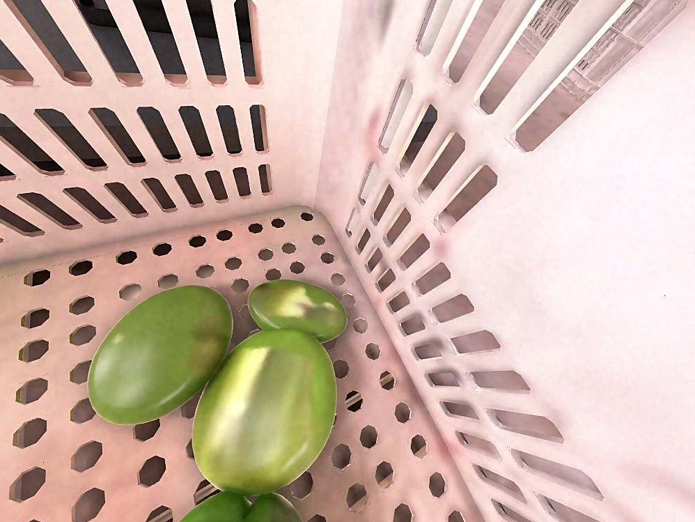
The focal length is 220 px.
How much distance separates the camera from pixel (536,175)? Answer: 60 mm
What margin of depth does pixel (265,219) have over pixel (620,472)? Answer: 127 mm
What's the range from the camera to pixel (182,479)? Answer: 110 mm
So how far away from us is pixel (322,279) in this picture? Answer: 176 mm
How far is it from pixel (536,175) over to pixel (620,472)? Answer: 87 mm
